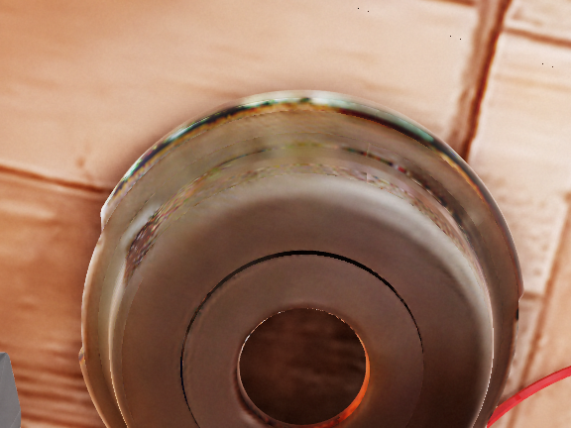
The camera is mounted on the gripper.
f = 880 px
<question>how far away is the round dark cap seen at (417, 207) from the camera in this shot
Use centimetres. Digits only.</question>
<answer>14.5</answer>
<question>What's the camera's distance to point (498, 125) (centimetres)? Digits only.</question>
<answer>17.2</answer>
<question>What's the distance to point (456, 181) from the camera position (centimetres)? Digits only.</question>
<answer>15.8</answer>
<question>Point (481, 149) vs point (192, 295), which is nearer the lens?</question>
<answer>point (192, 295)</answer>
<question>Given point (165, 200) and point (252, 338), return the one closer to the camera.</question>
<answer>point (165, 200)</answer>
<question>Say whether point (367, 236) is located less than 30 cm from the camera that shot this. Return a boolean.</question>
<answer>true</answer>
<question>Distance between the round dark cap seen at (417, 207) and point (252, 338) please
Use centimetres. Digits only.</question>
<answer>5.3</answer>
